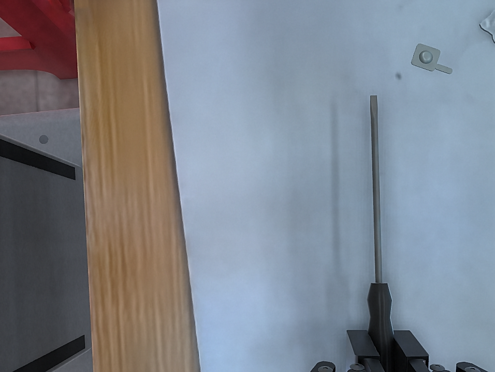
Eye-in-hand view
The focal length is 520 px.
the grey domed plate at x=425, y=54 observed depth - 21.4 centimetres
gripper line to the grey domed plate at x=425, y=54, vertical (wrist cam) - up by 10.9 centimetres
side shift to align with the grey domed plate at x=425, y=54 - right by 2.5 centimetres
